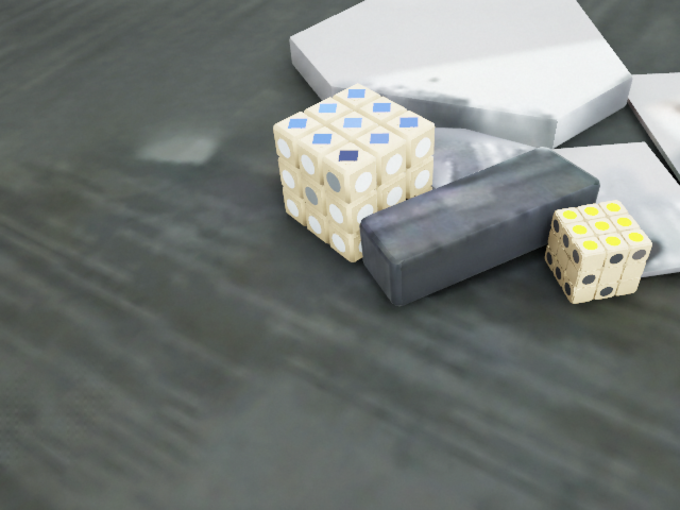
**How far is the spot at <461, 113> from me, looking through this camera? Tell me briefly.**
The spot at <461, 113> has a depth from the camera of 399 millimeters.

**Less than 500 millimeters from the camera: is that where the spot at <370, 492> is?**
yes

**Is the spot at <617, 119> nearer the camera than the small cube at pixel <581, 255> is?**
no

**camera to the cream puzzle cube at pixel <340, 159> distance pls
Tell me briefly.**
The cream puzzle cube at pixel <340, 159> has a depth from the camera of 306 millimeters.

